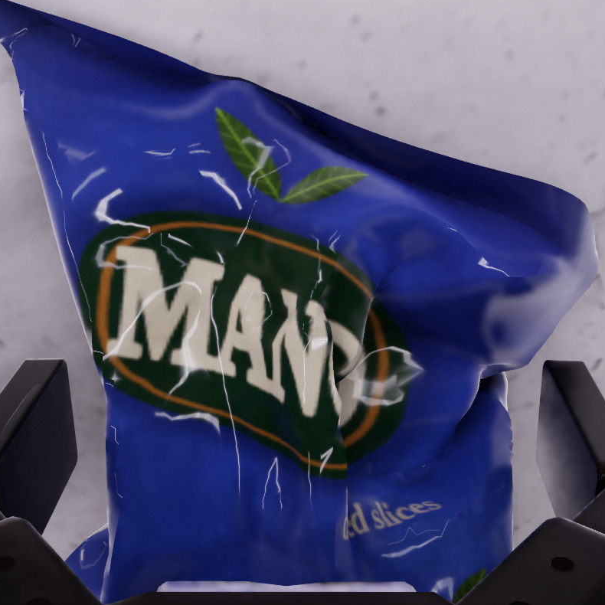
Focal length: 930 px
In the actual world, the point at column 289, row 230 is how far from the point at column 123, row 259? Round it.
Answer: 0.03 m
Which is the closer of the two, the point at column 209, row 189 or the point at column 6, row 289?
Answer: the point at column 209, row 189
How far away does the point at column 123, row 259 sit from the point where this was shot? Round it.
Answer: 0.15 m
